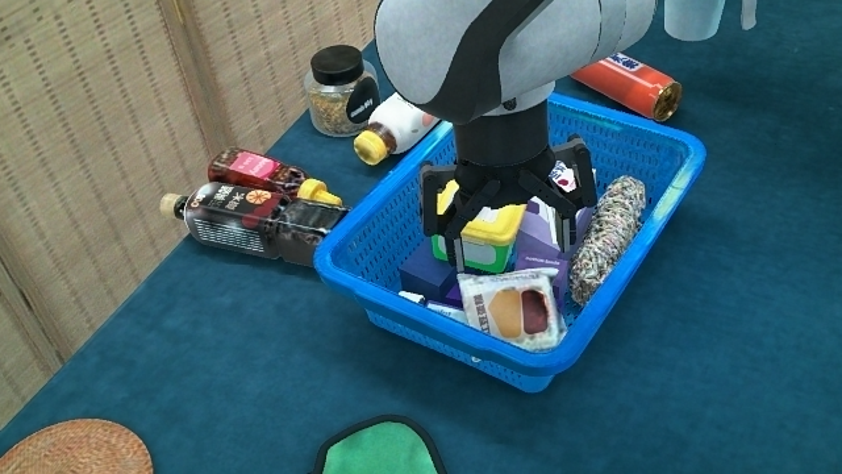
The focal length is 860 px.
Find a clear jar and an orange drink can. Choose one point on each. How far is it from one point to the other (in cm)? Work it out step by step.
Clear jar: pixel (338, 115), depth ≈ 106.8 cm
Orange drink can: pixel (649, 82), depth ≈ 102.9 cm
Offset in the image plane ≈ 37.5 cm
Depth offset = 106.8 − 102.9 = 3.9 cm
Total distance = √(offset in the image plane² + depth offset²) = √(37.5² + 3.9²) = 37.7 cm
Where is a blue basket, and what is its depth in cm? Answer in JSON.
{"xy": [671, 175], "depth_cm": 90.0}
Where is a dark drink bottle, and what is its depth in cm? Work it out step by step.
Location: (249, 217)
Opposite edges: (253, 255), (266, 191)
Size in pixels = √((266 − 253)² + (255 − 191)²) = 65 px
Physical size ≈ 7.1 cm
Distance = focal length × physical size / size in pixels = 860 × 7.1 / 65 = 93.9 cm
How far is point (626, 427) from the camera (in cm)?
75.0
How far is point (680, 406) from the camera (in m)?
0.760
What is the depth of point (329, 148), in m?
1.083
